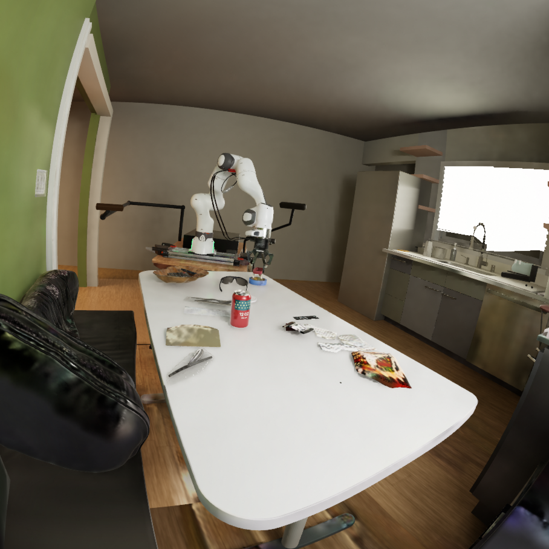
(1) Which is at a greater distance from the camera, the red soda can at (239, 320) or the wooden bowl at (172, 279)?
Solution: wooden bowl
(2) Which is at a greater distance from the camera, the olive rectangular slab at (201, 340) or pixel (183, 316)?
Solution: pixel (183, 316)
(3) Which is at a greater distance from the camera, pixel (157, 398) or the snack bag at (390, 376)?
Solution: pixel (157, 398)
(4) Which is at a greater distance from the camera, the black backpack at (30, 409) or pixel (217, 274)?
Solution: pixel (217, 274)
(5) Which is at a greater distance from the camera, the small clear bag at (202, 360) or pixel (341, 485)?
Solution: small clear bag at (202, 360)
